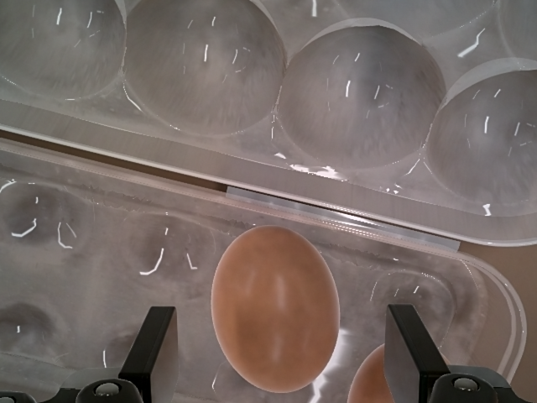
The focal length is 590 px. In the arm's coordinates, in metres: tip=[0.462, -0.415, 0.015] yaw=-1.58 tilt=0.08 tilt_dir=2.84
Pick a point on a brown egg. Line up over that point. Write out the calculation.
Brown egg: pixel (268, 314)
Going straight down, the gripper lands at: (281, 315)
Gap right in the picture ≈ -0.004 m
Gap up in the picture ≈ 0.000 m
Picture right, in the arm's axes = (cos(yaw), sin(yaw)) = (cos(-1.58), sin(-1.58)) = (-0.009, -1.000)
Picture up, in the arm's axes = (-sin(yaw), cos(yaw)) = (1.000, -0.009)
Move = gap right × picture right + gap up × picture up = -0.004 × (-0.009, -1.000) + 0.000 × (1.000, -0.009) = (0.000, 0.004) m
New position = tip + move = (0.462, -0.415) + (0.000, 0.004) = (0.462, -0.411) m
Length of the move = √(0.000² + 0.004²) = 0.004 m
Lined up before moving (within 0.02 m)? 0.004 < 0.02, so yes
